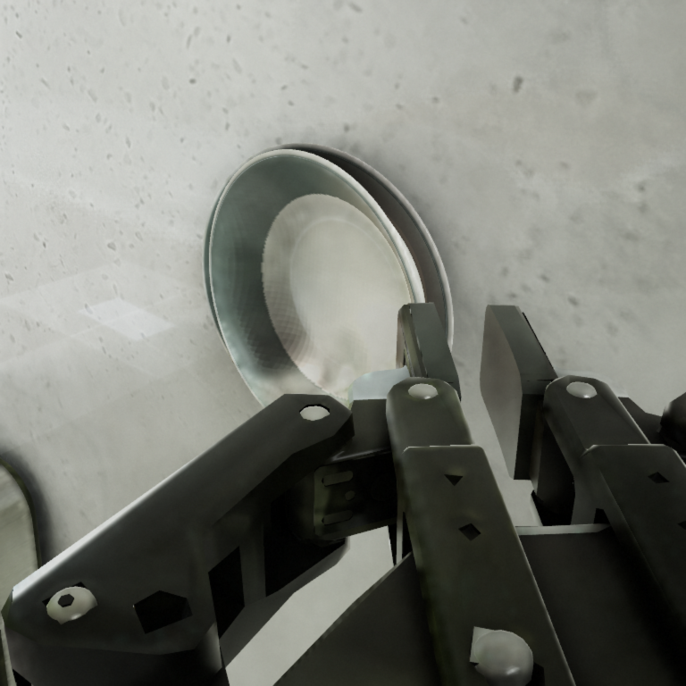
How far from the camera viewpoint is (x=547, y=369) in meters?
0.137

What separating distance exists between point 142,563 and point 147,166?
0.699 ft

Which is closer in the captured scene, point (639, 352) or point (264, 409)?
point (264, 409)

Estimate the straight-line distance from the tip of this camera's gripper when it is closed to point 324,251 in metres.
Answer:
0.069

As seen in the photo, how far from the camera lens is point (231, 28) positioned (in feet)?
0.771

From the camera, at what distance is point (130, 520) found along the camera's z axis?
9.7 centimetres

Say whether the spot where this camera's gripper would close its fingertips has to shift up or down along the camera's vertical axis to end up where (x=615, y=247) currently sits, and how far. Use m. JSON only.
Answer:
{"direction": "up", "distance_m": 0.024}

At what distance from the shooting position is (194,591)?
8.6 cm

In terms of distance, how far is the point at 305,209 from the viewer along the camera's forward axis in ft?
0.740

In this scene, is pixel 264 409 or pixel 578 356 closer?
pixel 264 409

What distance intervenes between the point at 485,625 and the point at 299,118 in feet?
0.603

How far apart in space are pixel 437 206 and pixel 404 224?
14 millimetres

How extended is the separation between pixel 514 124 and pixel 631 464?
11.7cm

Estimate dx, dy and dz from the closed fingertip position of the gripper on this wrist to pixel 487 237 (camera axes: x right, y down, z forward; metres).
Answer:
(0.014, -0.029, 0.036)

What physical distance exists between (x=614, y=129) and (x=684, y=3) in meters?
0.029

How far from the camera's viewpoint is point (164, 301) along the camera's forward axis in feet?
0.976

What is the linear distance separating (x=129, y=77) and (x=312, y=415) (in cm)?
19.4

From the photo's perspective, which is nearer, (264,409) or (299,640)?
(264,409)

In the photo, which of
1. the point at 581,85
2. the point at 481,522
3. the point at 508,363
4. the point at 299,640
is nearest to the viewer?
the point at 481,522

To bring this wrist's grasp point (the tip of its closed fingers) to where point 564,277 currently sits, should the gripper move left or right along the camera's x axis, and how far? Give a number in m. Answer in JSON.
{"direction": "right", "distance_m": 0.032}

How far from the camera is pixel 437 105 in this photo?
0.204m

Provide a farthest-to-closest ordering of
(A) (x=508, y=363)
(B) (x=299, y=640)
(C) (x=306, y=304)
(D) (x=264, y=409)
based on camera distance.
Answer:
(B) (x=299, y=640) → (C) (x=306, y=304) → (A) (x=508, y=363) → (D) (x=264, y=409)

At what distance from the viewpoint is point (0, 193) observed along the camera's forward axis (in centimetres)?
33.9

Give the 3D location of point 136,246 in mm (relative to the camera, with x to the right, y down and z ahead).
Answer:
(-79, -37, 296)

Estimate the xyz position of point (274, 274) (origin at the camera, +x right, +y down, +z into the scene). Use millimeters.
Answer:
(-22, -22, 245)

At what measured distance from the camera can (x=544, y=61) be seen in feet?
0.604

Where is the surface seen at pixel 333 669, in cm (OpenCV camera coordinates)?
(-0.1, 3.4, 8.1)
